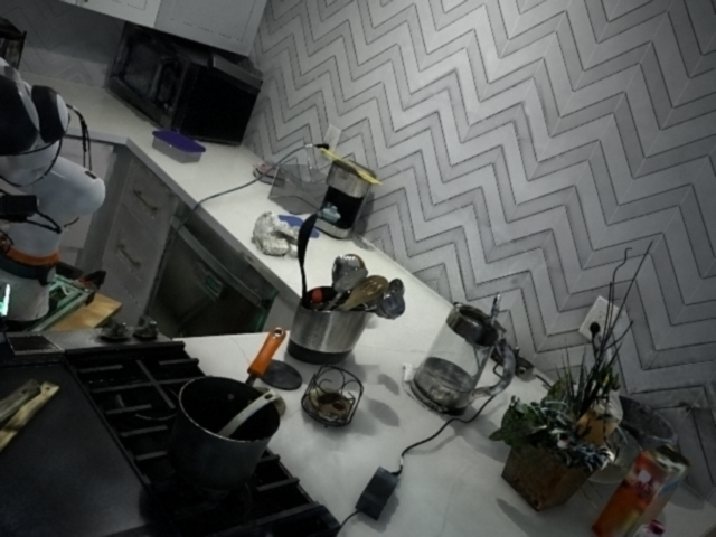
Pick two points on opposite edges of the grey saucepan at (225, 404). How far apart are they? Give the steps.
Physical size ≈ 16.9 cm
Edge pixels: (179, 394), (279, 416)
Size in pixels = sqrt((279 - 179)^2 + (416 - 394)^2) = 102 px
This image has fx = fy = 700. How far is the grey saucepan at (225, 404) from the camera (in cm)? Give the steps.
Depth = focal length * physical size / size in pixels = 700 * 16.9 / 102 = 116.0 cm
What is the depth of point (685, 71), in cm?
189.6
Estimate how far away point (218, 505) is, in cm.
110.4
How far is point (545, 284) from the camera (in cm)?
217.1
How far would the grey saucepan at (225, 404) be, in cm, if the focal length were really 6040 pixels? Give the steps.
Depth = focal length * physical size / size in pixels = 6040 * 16.9 / 102 = 1000.7 cm
